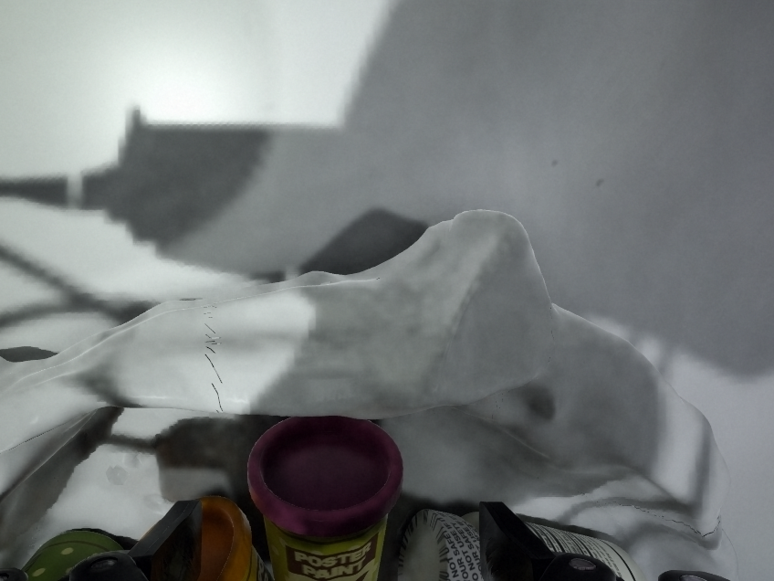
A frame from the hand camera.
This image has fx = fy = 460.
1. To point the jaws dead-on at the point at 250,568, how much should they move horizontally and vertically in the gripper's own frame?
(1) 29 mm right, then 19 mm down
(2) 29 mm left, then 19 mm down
2
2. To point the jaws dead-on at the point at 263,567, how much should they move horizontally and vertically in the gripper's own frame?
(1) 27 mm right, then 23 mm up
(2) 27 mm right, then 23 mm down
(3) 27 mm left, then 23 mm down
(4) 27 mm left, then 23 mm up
3
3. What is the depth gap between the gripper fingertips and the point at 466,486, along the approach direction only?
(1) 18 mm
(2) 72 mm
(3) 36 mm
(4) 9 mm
3
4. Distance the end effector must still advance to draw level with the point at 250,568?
6 mm
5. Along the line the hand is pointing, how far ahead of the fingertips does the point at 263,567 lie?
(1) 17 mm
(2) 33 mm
1
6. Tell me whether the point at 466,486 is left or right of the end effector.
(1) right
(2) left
1
